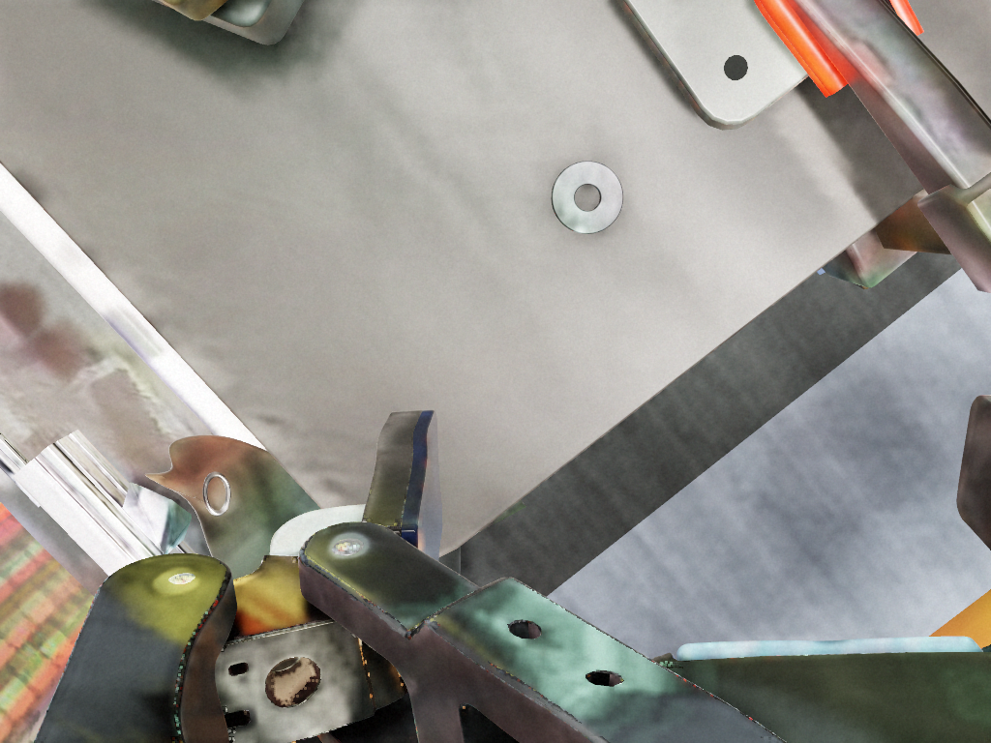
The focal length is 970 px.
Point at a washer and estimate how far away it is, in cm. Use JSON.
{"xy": [571, 172], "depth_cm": 25.6}
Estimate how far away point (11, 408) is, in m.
1.118
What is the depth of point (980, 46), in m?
0.256
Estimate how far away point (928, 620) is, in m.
1.201
